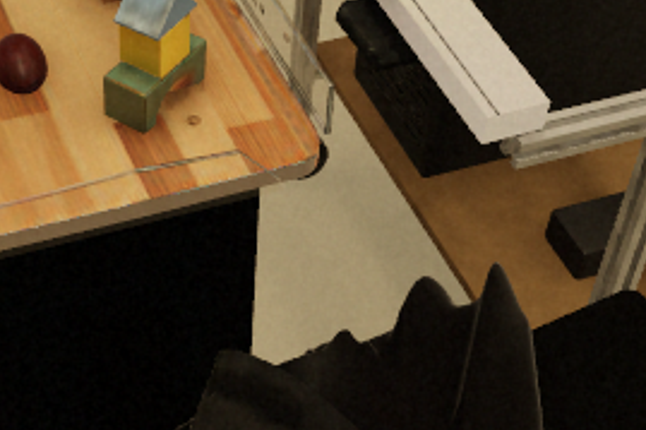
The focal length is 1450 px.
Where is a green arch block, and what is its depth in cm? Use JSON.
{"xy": [123, 87], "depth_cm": 80.4}
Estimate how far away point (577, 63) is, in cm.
128.8
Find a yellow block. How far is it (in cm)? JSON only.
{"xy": [157, 61], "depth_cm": 79.9}
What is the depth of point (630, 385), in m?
0.779
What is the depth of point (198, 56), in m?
0.830
